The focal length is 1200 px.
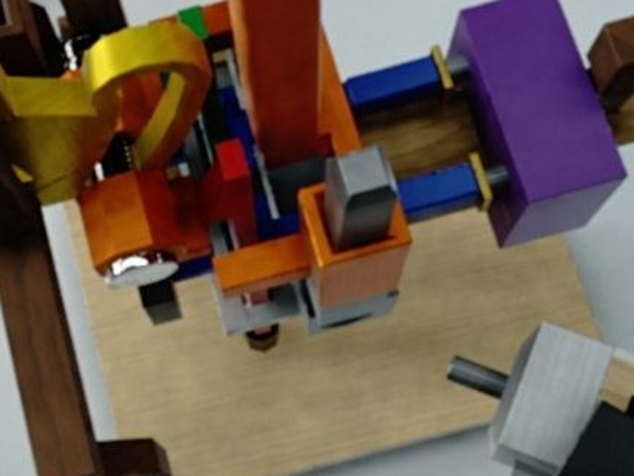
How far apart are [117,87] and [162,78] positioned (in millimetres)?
52

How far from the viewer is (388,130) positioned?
31.8 cm

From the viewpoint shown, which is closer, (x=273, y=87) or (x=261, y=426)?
(x=273, y=87)

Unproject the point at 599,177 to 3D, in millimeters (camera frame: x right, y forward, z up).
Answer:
(65, 292, 14)

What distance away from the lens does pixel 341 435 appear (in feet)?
1.373

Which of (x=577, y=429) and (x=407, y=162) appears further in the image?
(x=407, y=162)

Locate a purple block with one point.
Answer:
(543,142)

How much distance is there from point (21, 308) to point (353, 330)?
199 mm

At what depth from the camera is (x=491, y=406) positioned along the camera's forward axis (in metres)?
0.422

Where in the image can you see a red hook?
(227, 201)

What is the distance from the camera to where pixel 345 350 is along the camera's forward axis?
0.426m

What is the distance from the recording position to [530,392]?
25.9 centimetres

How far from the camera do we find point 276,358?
0.425 m

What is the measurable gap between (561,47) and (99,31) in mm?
114

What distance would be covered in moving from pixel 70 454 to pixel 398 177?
0.121 meters

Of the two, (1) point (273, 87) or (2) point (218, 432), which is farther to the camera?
(2) point (218, 432)

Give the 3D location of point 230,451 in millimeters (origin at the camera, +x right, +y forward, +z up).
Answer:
(-30, 416, -74)

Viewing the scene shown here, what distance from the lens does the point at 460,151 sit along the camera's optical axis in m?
0.317

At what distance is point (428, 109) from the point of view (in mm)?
320
